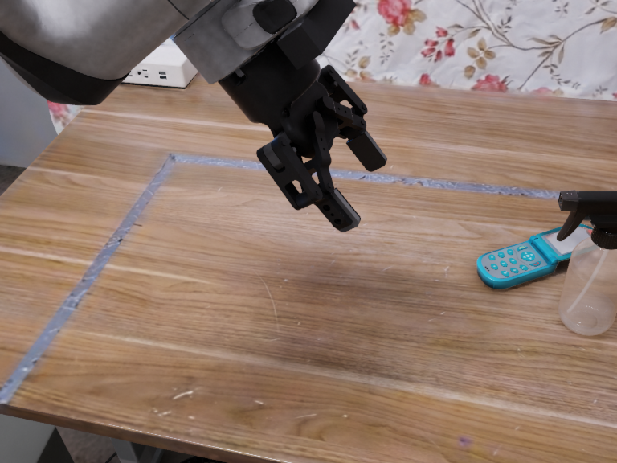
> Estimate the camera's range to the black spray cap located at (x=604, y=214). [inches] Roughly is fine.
27
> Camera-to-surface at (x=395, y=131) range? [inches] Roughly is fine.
44
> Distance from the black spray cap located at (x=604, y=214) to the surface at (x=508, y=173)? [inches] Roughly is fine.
13
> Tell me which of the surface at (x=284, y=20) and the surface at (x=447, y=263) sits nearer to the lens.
surface at (x=284, y=20)
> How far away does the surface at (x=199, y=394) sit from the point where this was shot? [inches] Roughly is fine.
30
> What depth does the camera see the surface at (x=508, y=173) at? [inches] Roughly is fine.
40
